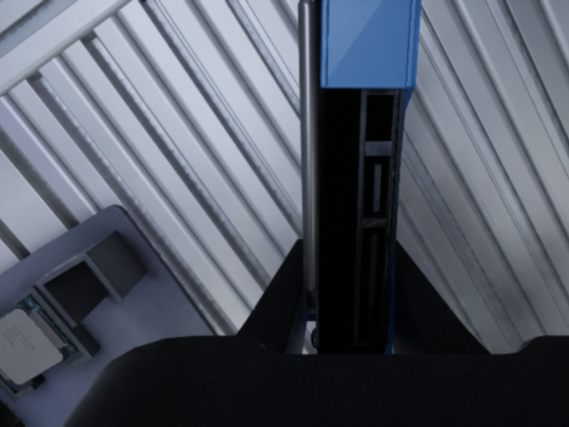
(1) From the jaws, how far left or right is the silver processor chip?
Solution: Left: 191 mm.
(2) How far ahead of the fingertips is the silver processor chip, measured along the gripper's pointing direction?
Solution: Roughly 53 mm.
